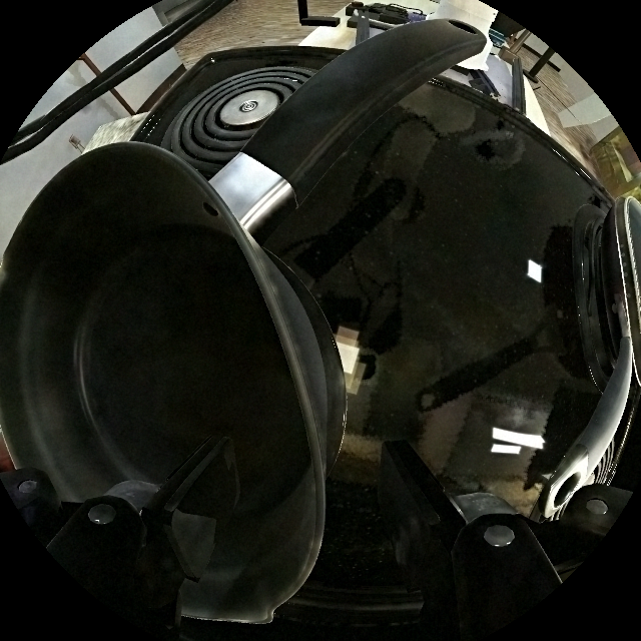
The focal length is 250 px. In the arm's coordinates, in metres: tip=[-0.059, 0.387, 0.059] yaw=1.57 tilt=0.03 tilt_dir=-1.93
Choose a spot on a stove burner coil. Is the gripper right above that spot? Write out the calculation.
Stove burner coil: pixel (238, 88)
Going straight down, the gripper lands at: (315, 410)
Gap right in the picture ≈ -0.076 m
Gap up in the picture ≈ 0.269 m
Picture right, in the arm's axes = (cos(yaw), sin(yaw)) = (cos(1.57), sin(1.57)) = (0.001, 1.000)
Picture up, in the arm's axes = (-sin(yaw), cos(yaw)) = (-1.000, 0.001)
Move = gap right * picture right + gap up * picture up = -0.076 * (0.001, 1.000) + 0.269 * (-1.000, 0.001) = (-0.269, -0.076) m
Target = tip + move = (-0.059, 0.387) + (-0.269, -0.076) = (-0.328, 0.311) m
Length of the move = sqrt((-0.269)^2 + (-0.076)^2) = 0.280 m
Lined up (within 0.02 m)? 0.280 >= 0.02, so no
